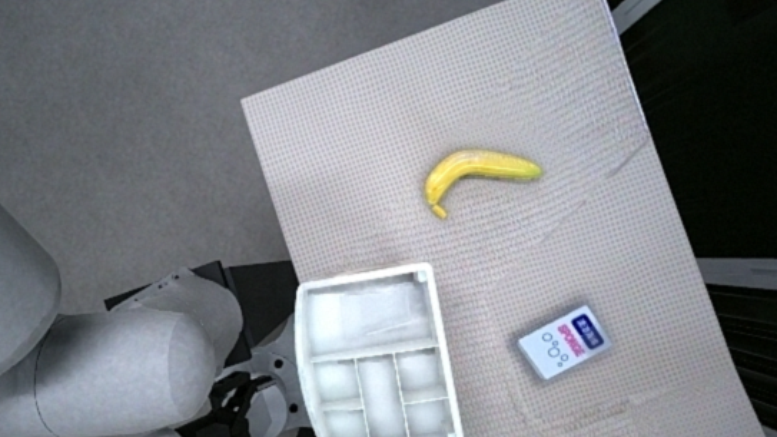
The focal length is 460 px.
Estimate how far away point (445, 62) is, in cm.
75.0
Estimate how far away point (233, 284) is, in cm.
77.1
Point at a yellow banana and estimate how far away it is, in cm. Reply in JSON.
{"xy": [440, 185], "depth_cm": 71.5}
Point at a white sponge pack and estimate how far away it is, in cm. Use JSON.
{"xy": [563, 354], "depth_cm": 70.7}
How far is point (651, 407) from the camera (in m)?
0.72
